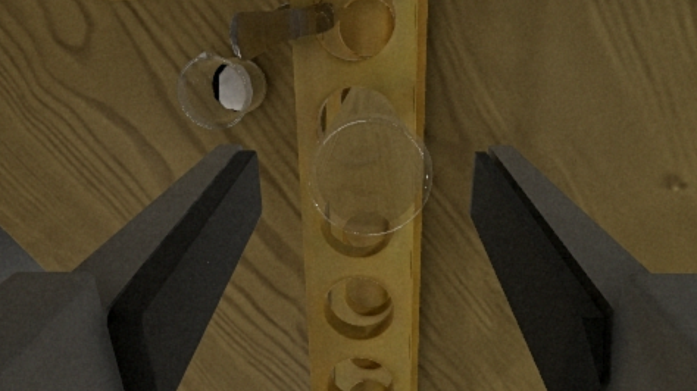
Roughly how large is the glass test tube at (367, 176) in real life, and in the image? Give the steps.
True size ≈ 2.1 cm
Edge pixels: (335, 226), (403, 122)
Size in pixels = √((403 − 335)² + (226 − 122)²) = 124 px
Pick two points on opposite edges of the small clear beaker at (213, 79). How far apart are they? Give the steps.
True size ≈ 3.7 cm
Edge pixels: (196, 57), (242, 116)
Size in pixels = √((242 − 196)² + (116 − 57)²) = 75 px
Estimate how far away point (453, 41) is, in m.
0.28
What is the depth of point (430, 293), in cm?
32.6
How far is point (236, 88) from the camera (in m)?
0.26
